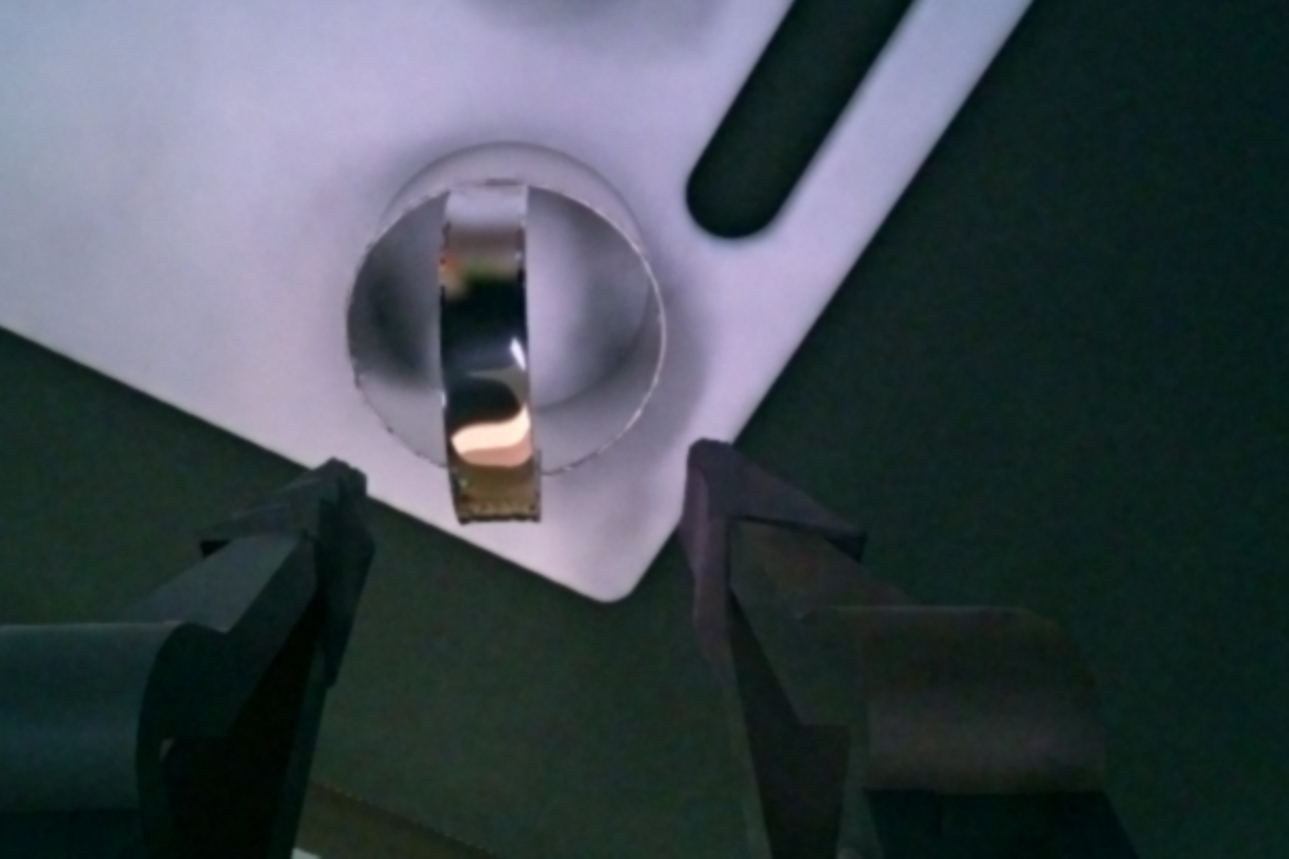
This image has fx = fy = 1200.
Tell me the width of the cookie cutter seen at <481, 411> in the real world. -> roughly 6.8 cm
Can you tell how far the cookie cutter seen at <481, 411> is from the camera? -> roughly 19.7 cm
